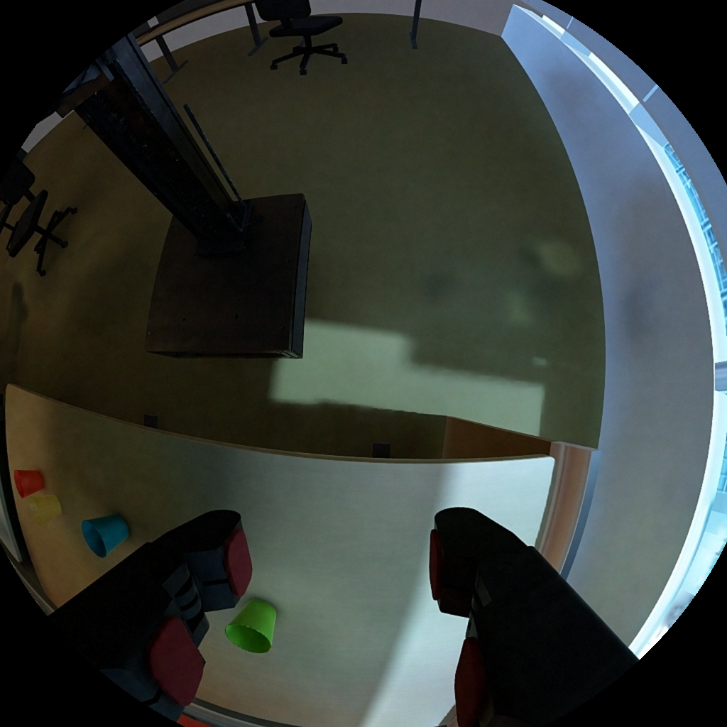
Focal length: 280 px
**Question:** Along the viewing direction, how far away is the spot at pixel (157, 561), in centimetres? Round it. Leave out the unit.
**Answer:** 7

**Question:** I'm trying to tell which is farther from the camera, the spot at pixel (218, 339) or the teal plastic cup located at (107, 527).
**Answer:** spot at pixel (218, 339)

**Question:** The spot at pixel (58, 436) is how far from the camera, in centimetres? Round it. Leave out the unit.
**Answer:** 35

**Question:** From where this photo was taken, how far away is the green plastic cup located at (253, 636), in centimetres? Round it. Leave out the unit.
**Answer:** 28

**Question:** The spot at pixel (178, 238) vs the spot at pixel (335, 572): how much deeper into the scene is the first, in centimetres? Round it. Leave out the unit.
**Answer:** 41

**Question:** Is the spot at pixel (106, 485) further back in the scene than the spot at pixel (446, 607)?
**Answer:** yes

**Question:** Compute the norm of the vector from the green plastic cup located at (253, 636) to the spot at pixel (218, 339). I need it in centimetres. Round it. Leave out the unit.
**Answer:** 72

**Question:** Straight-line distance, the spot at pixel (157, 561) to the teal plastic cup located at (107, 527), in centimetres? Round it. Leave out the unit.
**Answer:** 49

